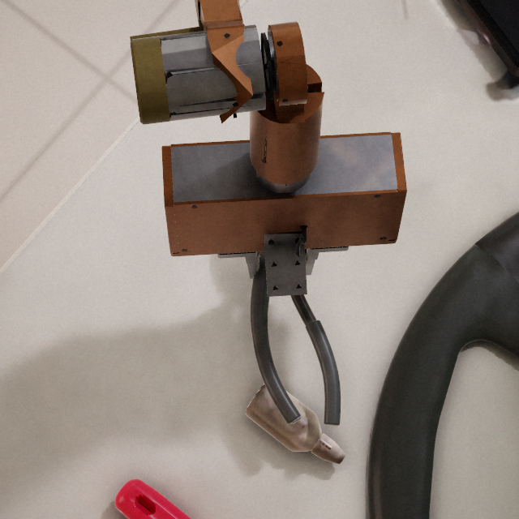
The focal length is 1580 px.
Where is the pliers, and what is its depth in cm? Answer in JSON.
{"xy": [261, 307], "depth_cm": 115.1}
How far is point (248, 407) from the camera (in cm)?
116.8
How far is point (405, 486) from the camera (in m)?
1.16
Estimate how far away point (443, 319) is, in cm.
119.2
